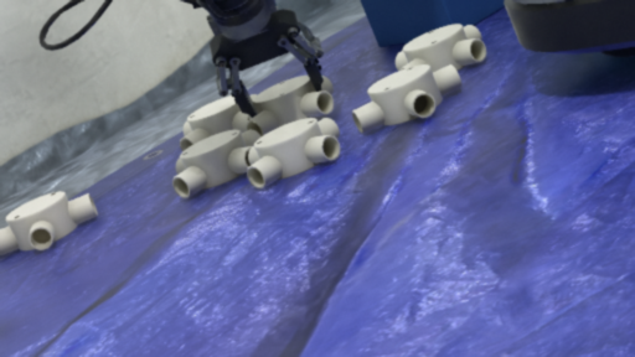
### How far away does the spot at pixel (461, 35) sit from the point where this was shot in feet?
That's 8.4 ft.

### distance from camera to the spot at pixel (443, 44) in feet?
That's 8.3 ft.

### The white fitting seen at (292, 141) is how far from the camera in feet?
It's roughly 7.9 ft from the lens.

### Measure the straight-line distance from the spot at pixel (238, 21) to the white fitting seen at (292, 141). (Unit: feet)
The distance is about 0.5 ft.

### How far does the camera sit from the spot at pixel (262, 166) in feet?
The depth is 7.8 ft.

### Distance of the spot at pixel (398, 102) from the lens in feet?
Approximately 7.9 ft.

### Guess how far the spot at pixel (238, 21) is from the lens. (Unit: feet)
Depth: 8.1 ft.

